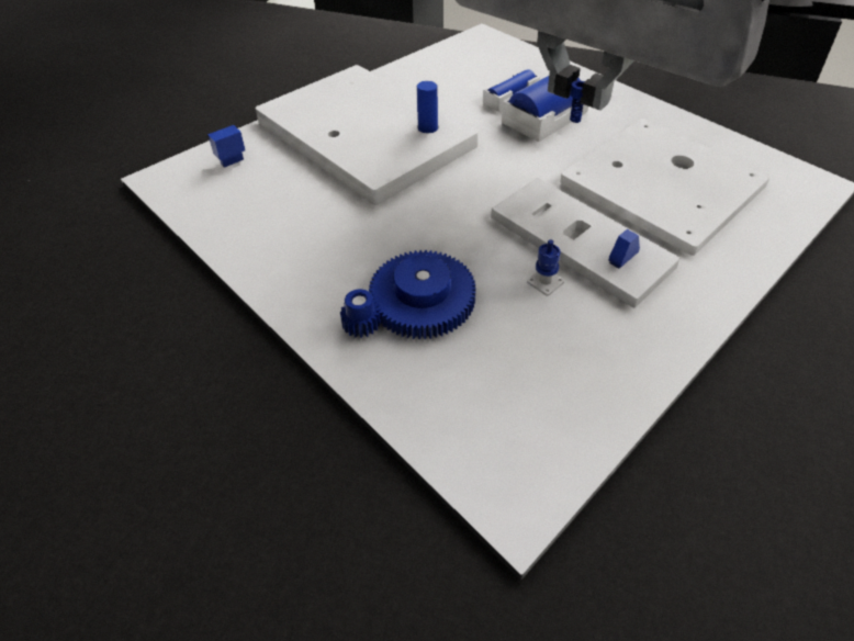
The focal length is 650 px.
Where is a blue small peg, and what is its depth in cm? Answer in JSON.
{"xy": [220, 141], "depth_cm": 47.1}
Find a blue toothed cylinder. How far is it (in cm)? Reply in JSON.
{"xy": [367, 317], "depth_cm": 36.3}
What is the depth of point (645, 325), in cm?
37.9
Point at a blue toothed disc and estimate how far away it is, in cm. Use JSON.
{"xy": [435, 316], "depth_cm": 36.7}
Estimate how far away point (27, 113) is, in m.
0.551
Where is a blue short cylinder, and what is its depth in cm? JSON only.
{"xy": [427, 121], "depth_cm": 49.6}
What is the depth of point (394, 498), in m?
0.306
